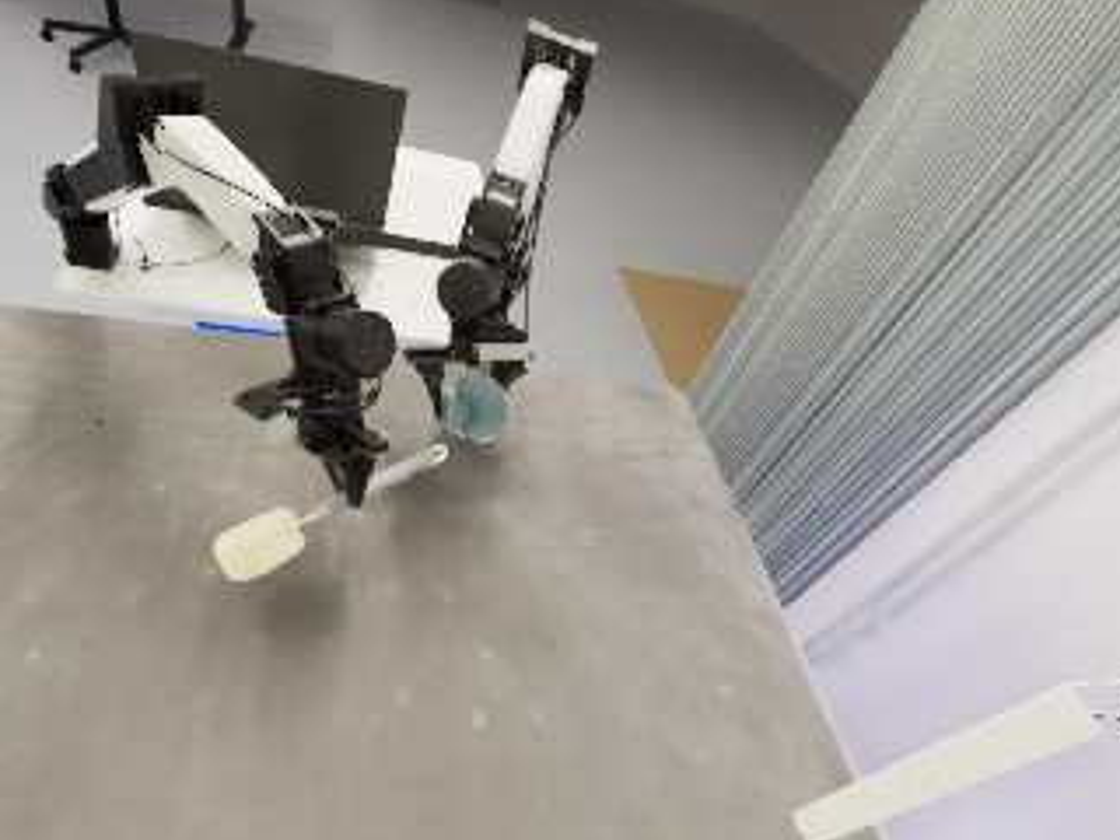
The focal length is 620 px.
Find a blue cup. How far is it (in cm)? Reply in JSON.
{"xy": [467, 414], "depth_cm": 87.8}
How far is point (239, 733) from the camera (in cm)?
55.5
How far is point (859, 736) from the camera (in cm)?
149.8
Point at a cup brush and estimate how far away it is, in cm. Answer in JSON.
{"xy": [271, 540], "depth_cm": 59.9}
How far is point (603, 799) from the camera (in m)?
0.602
